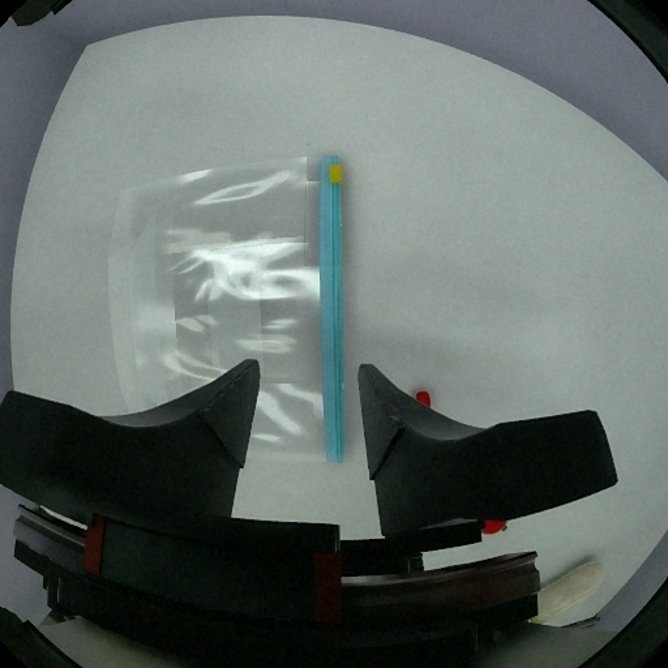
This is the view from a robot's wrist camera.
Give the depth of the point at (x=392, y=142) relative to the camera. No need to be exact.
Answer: 0.20 metres
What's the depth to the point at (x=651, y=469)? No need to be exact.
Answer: 0.23 metres
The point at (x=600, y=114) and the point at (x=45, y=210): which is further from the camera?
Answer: the point at (x=45, y=210)
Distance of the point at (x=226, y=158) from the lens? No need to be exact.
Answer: 0.21 metres
